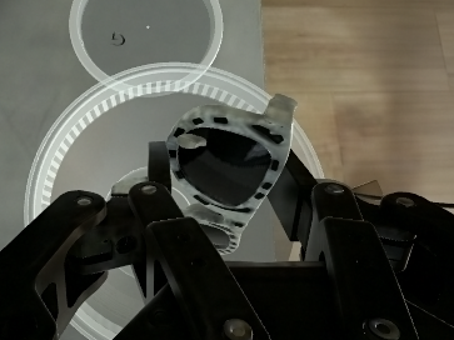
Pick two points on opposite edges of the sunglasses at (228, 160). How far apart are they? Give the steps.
Actual span ≈ 4.3 cm
Edge pixels: (172, 127), (272, 186)
Span in pixels = √((272 - 172)² + (186 - 127)²) = 116 px
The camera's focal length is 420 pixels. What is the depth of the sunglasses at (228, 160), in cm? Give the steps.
Distance from the camera = focal length × actual span / span in pixels = 420 × 4.3 / 116 = 15.6 cm
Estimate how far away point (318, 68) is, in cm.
101.1
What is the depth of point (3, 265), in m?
0.089
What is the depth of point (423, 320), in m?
0.082
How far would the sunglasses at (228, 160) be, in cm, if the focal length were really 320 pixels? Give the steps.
Distance from the camera = focal length × actual span / span in pixels = 320 × 4.3 / 116 = 11.9 cm
